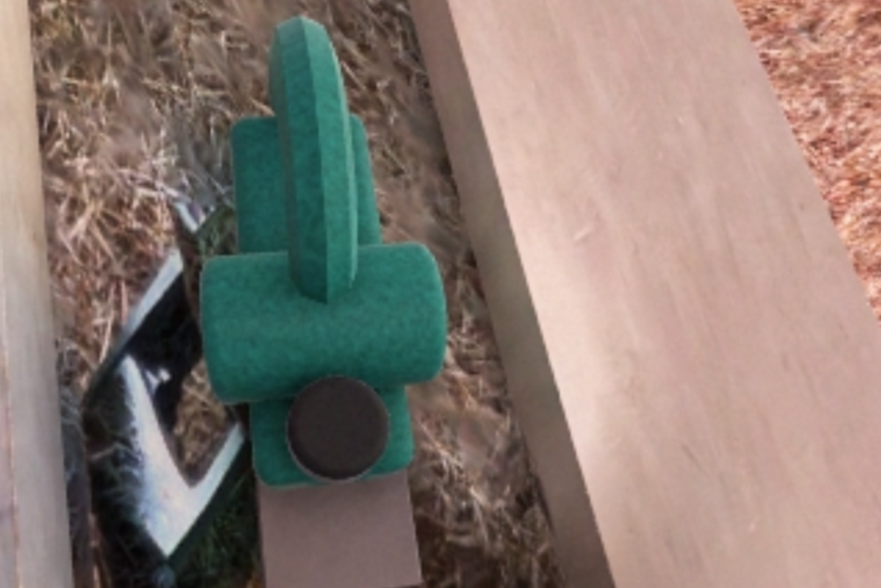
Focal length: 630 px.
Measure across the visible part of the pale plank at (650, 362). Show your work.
Physical span ~ 20.0 cm
Edge pixels: (518, 423), (856, 270)
Apparent span = sqrt((856 - 518)**2 + (423 - 270)**2) = 371 px
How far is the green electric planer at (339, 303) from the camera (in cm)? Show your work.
Physical span ~ 10.5 cm
Edge pixels: (202, 325), (443, 288)
Apparent span = sqrt((443 - 202)**2 + (325 - 288)**2) = 244 px
Depth = focal length * physical span / apparent span = 630 * 10.5 / 244 = 27.1 cm
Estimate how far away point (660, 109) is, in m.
0.365
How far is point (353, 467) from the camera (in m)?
0.257
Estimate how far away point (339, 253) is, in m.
0.253
